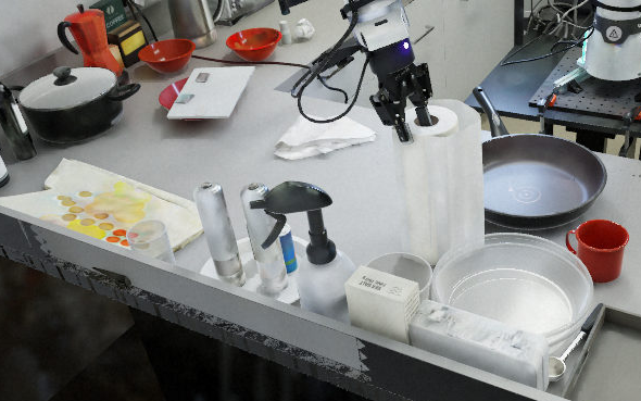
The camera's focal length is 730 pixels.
- What's the range from the camera to the white napkin seen at (303, 136)?
(A) 177 centimeters
(B) 294 centimeters
(C) 487 centimeters
- A
- How far back from the lens is the dark frying pan seen at (536, 183)?
(A) 1483 centimeters
(B) 324 centimeters
(C) 693 centimeters
(D) 152 centimeters
- D
- please estimate depth for the clear drinking cup seen at (158, 241)
(A) 260 centimeters
(B) 134 centimeters
- B
- From the camera's point of view, which is nearer: the spot at (424, 355) or the spot at (228, 104)?
(A) the spot at (424, 355)
(B) the spot at (228, 104)
- A
- What is the distance between the camera and the spot at (76, 387)?
(A) 114 centimeters
(B) 550 centimeters
(C) 1208 centimeters
(D) 250 centimeters
- D
- Find the distance between the spot at (200, 261) and the camera.
(A) 230 centimeters
(B) 146 centimeters
- B
- Farther one, the spot at (553, 377) or the spot at (265, 378)?
(A) the spot at (553, 377)
(B) the spot at (265, 378)
- B
- How much is the distance from the white napkin seen at (303, 136) to the dark frying pan seen at (536, 183)?
(A) 37 centimeters
(B) 87 centimeters
(C) 57 centimeters
- C
